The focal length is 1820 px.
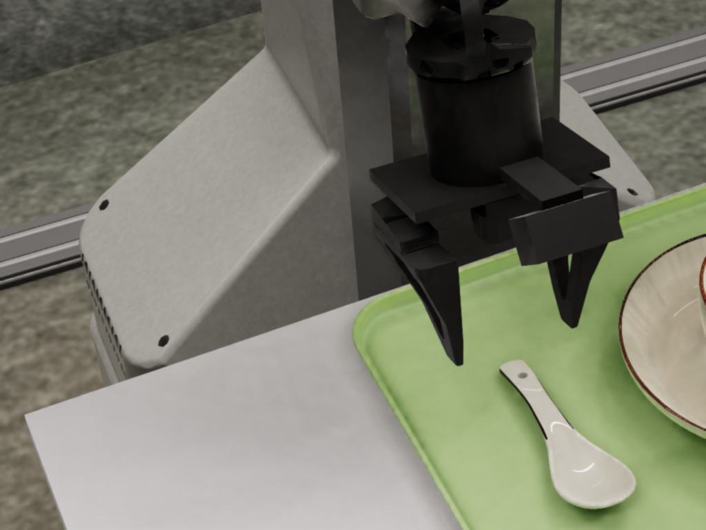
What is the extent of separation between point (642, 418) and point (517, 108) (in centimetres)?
27.2

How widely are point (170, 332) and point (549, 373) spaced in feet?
1.525

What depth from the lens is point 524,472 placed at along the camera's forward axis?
103.7 centimetres

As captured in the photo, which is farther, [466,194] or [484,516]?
[484,516]

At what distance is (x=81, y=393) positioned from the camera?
1940 millimetres

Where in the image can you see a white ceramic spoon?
(583,459)

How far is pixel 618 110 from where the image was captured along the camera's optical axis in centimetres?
222.0

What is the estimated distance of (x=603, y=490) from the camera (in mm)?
1017

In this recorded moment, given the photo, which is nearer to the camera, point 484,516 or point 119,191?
point 484,516

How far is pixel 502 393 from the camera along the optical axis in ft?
3.548

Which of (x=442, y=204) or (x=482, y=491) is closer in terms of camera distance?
(x=442, y=204)

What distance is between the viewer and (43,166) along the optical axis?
2213 mm

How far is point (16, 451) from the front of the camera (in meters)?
1.887

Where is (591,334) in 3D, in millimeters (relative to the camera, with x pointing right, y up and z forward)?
(146, -42, 1111)

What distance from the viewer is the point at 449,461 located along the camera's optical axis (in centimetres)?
104.6

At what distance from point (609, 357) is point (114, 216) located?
2.010 ft

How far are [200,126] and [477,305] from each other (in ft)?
1.646

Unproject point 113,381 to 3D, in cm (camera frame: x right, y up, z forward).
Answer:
(-21.2, -10.3, 161.1)
